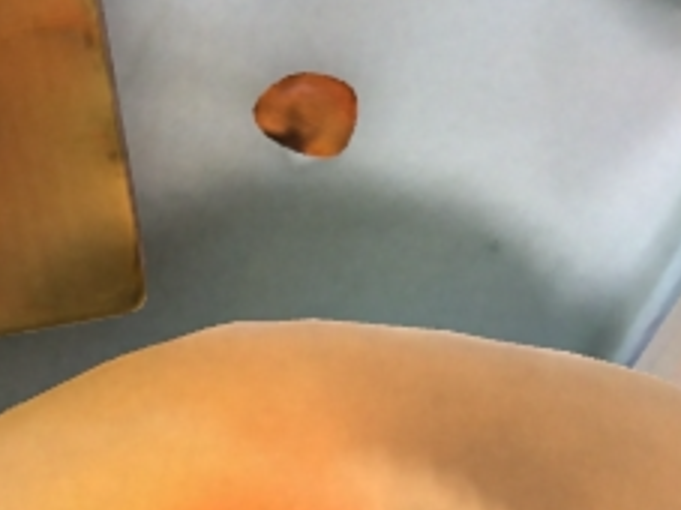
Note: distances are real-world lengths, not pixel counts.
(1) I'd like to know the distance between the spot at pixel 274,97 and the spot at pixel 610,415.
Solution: Approx. 0.165 m.
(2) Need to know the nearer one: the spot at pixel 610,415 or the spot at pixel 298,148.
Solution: The spot at pixel 610,415.
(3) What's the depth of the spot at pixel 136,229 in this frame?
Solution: Approx. 0.272 m.
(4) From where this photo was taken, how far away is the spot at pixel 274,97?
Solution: Approx. 0.273 m.
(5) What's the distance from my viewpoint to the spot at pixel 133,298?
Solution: Approx. 0.276 m.
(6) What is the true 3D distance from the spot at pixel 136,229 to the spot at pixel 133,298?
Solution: Approx. 0.012 m.
